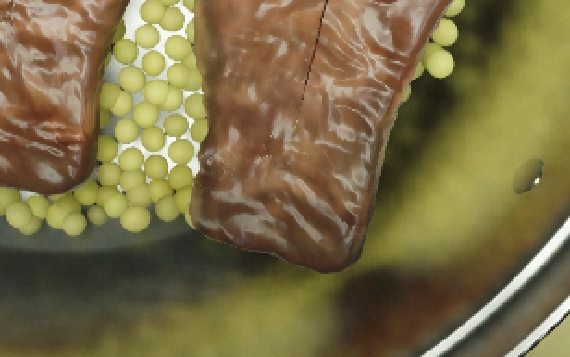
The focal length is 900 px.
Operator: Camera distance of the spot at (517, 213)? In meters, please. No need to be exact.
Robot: Estimated at 0.19 m.
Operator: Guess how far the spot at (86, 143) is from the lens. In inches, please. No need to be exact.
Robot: 8 in, roughly.
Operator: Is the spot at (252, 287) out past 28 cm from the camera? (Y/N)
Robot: N
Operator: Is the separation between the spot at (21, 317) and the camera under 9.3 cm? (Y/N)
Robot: N
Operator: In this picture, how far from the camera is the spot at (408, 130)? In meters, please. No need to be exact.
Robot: That's 0.23 m.
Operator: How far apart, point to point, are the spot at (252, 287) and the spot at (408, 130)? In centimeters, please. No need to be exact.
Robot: roughly 5 cm
